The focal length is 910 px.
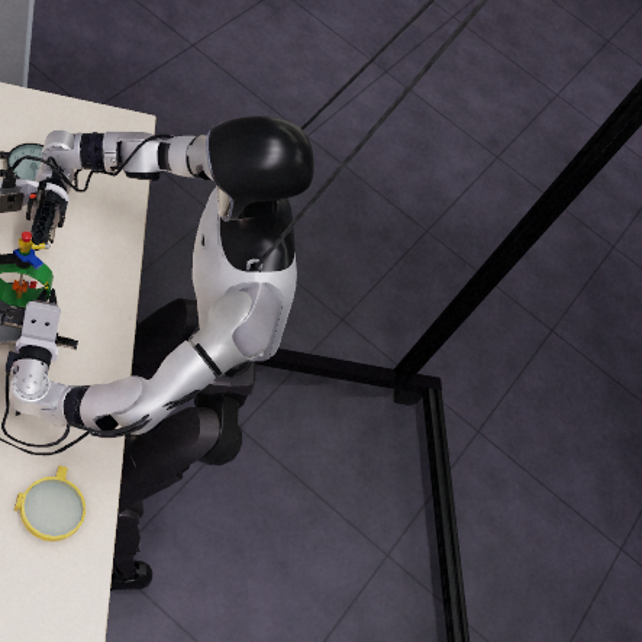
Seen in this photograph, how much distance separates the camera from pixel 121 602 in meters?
2.040

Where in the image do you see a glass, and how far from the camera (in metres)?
[60, 516], 1.303 metres

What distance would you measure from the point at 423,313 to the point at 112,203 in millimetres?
1361

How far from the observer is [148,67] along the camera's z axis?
2.976 metres

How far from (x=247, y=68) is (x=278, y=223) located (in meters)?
1.993

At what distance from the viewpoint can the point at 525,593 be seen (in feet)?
7.953

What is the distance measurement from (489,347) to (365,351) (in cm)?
41.5

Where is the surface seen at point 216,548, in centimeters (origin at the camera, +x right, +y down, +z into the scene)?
(-25.4, 55.5, 219.0)

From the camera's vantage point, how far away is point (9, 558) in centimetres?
126.3

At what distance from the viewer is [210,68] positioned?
3.069 metres

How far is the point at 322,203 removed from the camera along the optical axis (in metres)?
2.916

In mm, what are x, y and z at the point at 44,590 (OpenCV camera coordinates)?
(-394, 384, 1256)

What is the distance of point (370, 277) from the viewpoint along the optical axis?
9.256ft

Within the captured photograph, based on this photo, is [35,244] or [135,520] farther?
[135,520]

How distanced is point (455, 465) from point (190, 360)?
1492 mm

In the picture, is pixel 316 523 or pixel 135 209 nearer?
pixel 135 209

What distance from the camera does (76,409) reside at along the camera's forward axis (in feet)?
4.091

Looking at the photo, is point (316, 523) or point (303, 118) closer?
point (316, 523)
